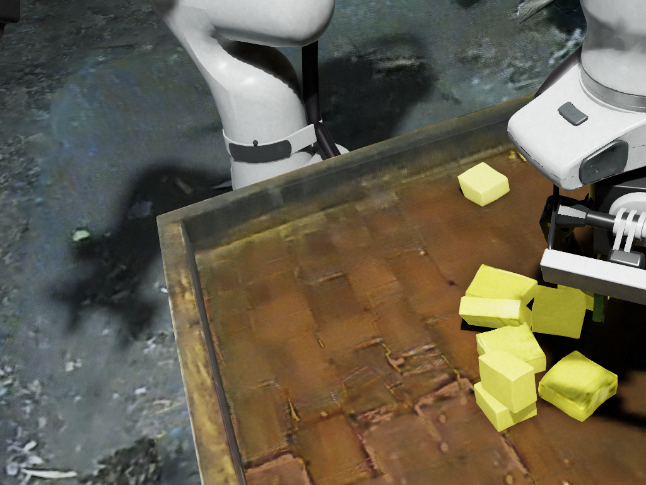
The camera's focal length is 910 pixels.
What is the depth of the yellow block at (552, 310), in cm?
74.1
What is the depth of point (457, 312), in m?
0.793
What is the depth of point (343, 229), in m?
0.925
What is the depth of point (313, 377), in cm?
76.8
